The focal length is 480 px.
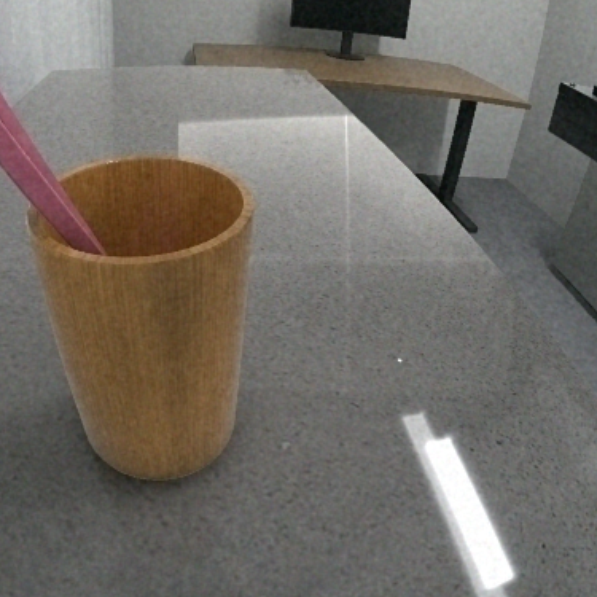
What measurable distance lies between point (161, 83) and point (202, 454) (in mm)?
739

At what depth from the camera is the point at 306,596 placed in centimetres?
17.7

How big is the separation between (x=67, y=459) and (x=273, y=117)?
1.857 ft

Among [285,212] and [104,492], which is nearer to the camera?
[104,492]

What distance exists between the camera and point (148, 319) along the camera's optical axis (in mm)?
143

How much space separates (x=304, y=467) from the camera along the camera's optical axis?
0.754 ft

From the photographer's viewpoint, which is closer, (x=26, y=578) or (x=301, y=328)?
(x=26, y=578)

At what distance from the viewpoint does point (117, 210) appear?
19.6cm

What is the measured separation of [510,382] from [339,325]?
0.12 metres

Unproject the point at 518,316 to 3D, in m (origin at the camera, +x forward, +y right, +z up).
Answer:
(0.348, 0.172, -0.017)

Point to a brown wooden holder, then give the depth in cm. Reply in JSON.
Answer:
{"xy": [145, 296], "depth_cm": 13.7}

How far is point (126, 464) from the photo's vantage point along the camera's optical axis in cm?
20.0

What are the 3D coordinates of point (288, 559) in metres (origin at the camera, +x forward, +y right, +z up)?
(0.190, -0.002, -0.116)

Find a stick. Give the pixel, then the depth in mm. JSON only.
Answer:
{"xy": [56, 214], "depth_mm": 133}

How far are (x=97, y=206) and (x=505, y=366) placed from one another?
0.27 meters

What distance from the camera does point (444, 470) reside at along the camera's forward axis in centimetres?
23.6

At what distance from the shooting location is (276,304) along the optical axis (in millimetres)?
326

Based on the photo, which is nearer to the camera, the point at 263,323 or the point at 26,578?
the point at 26,578

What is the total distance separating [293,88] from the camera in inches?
31.63
